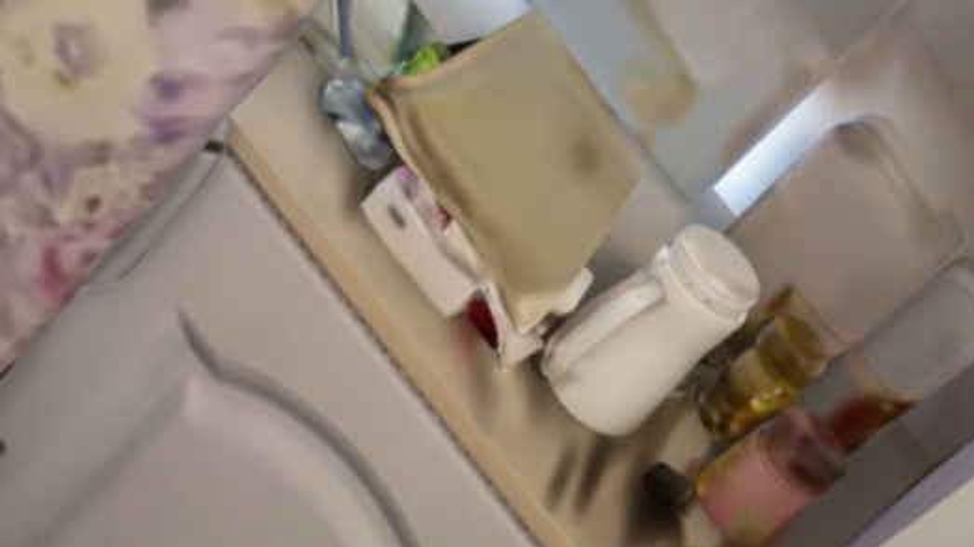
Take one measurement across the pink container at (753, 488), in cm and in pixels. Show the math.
Actual size ~ 5.6 cm
Opposite edges: (726, 451), (780, 524)
Size in pixels = sqrt((780 - 726)**2 + (524 - 451)**2) = 91 px
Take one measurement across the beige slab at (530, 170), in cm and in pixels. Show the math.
Actual size ~ 14.6 cm
Opposite edges: (454, 55), (588, 258)
Size in pixels = sqrt((588 - 454)**2 + (258 - 55)**2) = 243 px
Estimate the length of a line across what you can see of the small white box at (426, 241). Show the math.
Actual size ~ 8.7 cm
Opposite edges: (379, 182), (473, 299)
Size in pixels = sqrt((473 - 379)**2 + (299 - 182)**2) = 150 px
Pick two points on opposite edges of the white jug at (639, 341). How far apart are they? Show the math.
Actual size ~ 7.1 cm
Opposite edges: (595, 297), (679, 382)
Size in pixels = sqrt((679 - 595)**2 + (382 - 297)**2) = 120 px
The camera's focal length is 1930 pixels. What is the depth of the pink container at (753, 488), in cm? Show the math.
Depth = focal length * actual size / size in pixels = 1930 * 5.6 / 91 = 118.8 cm
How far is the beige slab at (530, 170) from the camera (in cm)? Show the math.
Depth = focal length * actual size / size in pixels = 1930 * 14.6 / 243 = 116.0 cm
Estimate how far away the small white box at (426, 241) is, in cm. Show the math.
Depth = focal length * actual size / size in pixels = 1930 * 8.7 / 150 = 111.9 cm
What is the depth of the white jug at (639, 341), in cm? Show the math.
Depth = focal length * actual size / size in pixels = 1930 * 7.1 / 120 = 114.2 cm
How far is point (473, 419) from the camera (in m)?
1.098
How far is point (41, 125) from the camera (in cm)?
102.0
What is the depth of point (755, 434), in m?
1.185
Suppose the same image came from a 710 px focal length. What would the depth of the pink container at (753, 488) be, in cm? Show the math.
Depth = focal length * actual size / size in pixels = 710 * 5.6 / 91 = 43.7 cm
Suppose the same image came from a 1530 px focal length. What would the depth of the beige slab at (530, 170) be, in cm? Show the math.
Depth = focal length * actual size / size in pixels = 1530 * 14.6 / 243 = 91.9 cm
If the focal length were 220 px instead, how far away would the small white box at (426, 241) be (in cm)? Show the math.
Depth = focal length * actual size / size in pixels = 220 * 8.7 / 150 = 12.8 cm
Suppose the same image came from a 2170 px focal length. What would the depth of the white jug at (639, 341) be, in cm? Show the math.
Depth = focal length * actual size / size in pixels = 2170 * 7.1 / 120 = 128.4 cm
